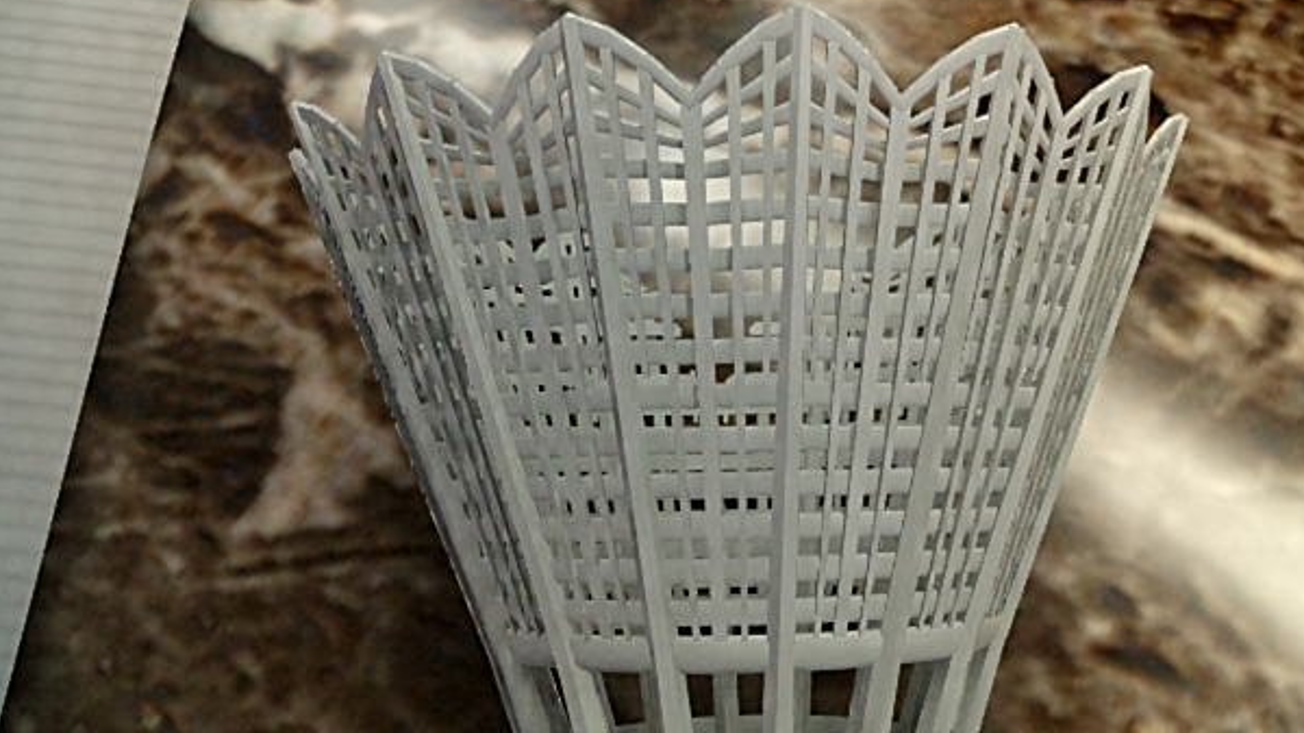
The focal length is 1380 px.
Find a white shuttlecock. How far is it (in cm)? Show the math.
Location: (440, 362)
Opposite edges: (374, 367), (1101, 367)
Span in pixels = 1101 - 374 = 727 px
True span ~ 4.7 cm
Depth = focal length * true span / span in pixels = 1380 * 4.7 / 727 = 8.9 cm
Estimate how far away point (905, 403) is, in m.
0.079
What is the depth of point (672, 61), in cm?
13.8
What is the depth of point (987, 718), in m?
0.114
